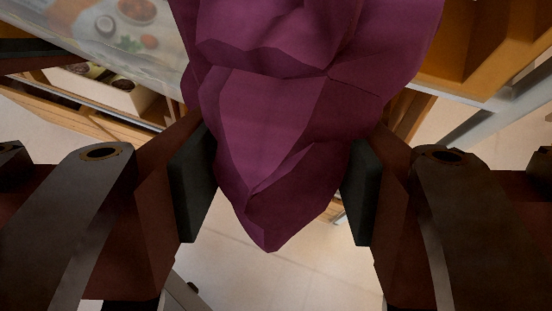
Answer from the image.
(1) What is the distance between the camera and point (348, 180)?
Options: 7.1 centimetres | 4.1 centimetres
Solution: 7.1 centimetres
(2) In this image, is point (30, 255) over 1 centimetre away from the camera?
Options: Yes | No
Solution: Yes
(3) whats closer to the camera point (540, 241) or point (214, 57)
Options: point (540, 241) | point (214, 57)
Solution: point (540, 241)
